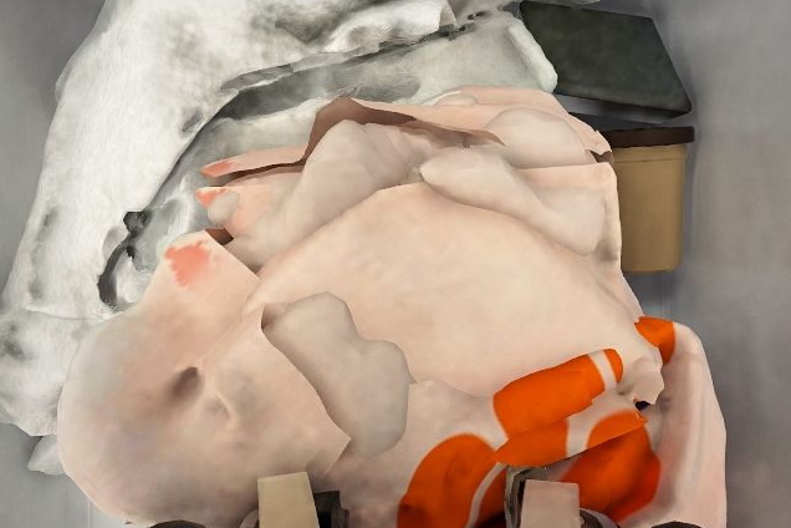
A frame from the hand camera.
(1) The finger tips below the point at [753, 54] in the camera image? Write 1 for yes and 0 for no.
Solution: 1.
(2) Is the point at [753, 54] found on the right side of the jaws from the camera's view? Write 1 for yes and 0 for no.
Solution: 1
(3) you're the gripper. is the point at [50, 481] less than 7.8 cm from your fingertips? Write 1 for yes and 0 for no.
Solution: 0
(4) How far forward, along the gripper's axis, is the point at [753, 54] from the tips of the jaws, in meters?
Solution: Roughly 0.03 m ahead of the tips.
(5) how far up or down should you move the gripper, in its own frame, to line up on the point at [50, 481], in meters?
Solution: Move the gripper 0.04 m down.
